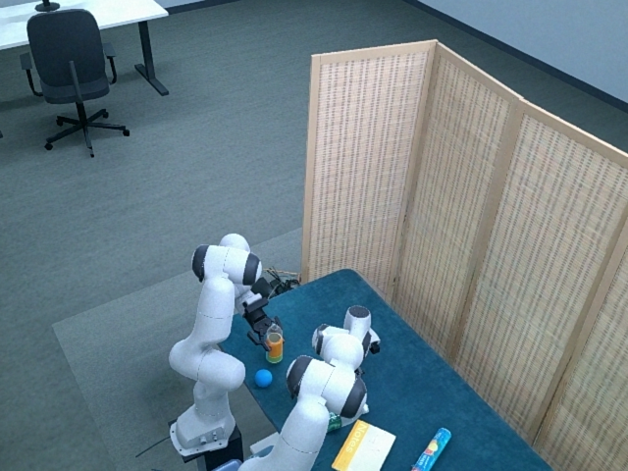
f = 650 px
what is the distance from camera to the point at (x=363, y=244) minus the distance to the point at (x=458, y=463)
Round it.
About 0.8 m further away.
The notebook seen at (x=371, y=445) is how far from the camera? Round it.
Maybe 2.2 m.
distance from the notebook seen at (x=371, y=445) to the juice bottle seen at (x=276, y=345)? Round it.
Around 0.5 m, point to point.
